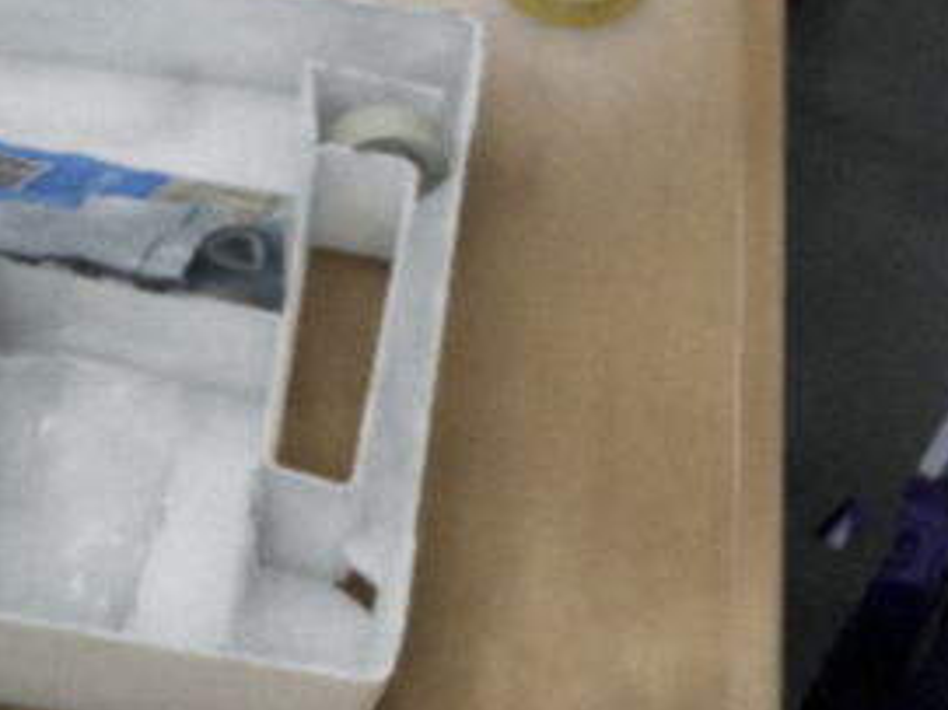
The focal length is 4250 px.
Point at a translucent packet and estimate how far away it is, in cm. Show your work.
Location: (138, 435)
Edge pixels: (34, 482), (160, 512)
Span in pixels = √((160 − 34)² + (512 − 482)²) = 130 px
Physical span ≈ 3.4 cm
Distance = focal length × physical span / span in pixels = 4250 × 3.4 / 130 = 111.2 cm
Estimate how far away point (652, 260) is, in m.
1.19
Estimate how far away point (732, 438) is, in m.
1.15
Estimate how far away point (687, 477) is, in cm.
113.6
